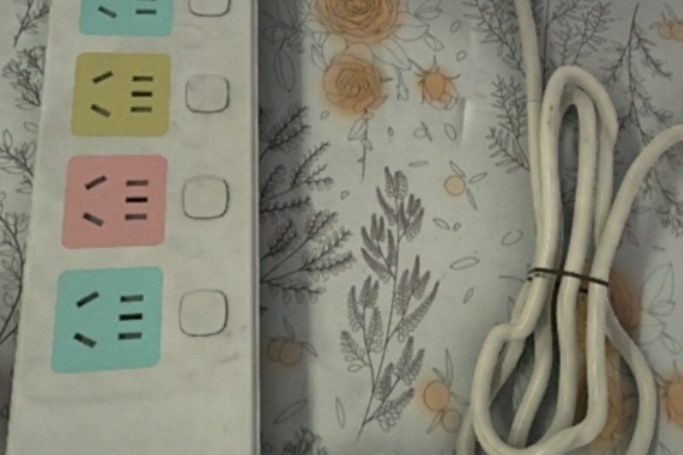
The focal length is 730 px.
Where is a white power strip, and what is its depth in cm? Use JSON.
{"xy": [92, 331], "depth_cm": 24.6}
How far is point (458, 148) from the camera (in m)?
0.328
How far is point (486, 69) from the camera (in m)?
0.345
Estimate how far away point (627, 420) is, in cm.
30.2
